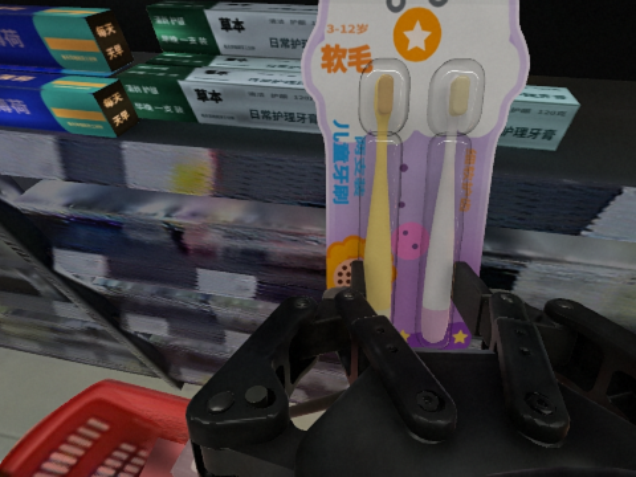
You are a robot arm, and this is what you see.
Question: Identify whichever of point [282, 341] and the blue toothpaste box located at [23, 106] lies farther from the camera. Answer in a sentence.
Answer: Of point [282, 341] and the blue toothpaste box located at [23, 106], the one farther from the camera is the blue toothpaste box located at [23, 106].

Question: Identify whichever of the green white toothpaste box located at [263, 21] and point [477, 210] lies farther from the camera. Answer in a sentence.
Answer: Of the green white toothpaste box located at [263, 21] and point [477, 210], the one farther from the camera is the green white toothpaste box located at [263, 21].

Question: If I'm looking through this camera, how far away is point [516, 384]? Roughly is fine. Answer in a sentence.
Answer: Measured from the camera, point [516, 384] is 7 cm away.

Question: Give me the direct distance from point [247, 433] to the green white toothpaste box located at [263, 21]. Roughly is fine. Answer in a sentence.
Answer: The distance of point [247, 433] from the green white toothpaste box located at [263, 21] is about 40 cm.

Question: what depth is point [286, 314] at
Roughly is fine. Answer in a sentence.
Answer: Point [286, 314] sits 11 cm from the camera.

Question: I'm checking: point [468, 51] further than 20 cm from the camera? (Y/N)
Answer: N

